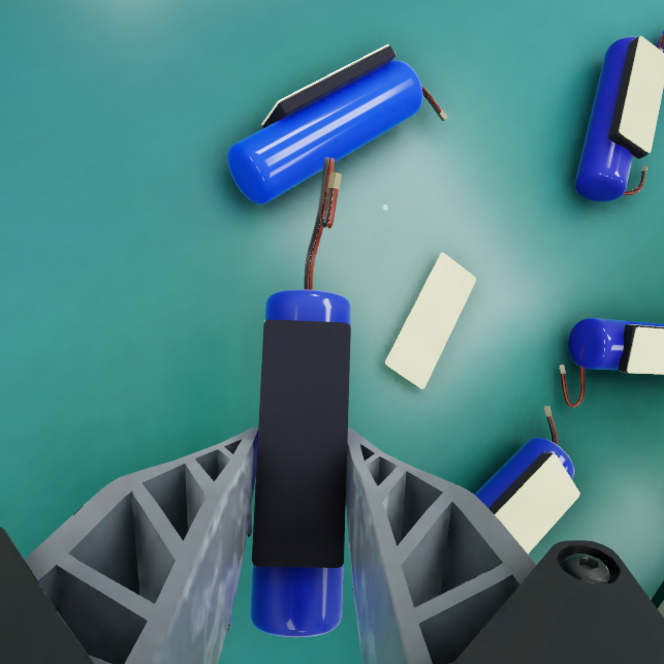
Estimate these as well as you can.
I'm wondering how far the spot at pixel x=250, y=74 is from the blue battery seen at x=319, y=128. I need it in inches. 1.3 inches
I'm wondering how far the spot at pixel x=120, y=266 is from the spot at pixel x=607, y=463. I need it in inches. 6.9 inches
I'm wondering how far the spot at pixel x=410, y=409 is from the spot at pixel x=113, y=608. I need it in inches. 5.2 inches
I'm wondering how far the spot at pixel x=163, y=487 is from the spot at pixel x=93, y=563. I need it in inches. 0.7 inches
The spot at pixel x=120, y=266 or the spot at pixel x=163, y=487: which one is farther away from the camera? The spot at pixel x=120, y=266
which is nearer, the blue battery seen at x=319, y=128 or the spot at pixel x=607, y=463 The blue battery seen at x=319, y=128
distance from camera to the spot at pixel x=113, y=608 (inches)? 2.4 inches
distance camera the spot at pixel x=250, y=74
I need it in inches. 7.1 inches
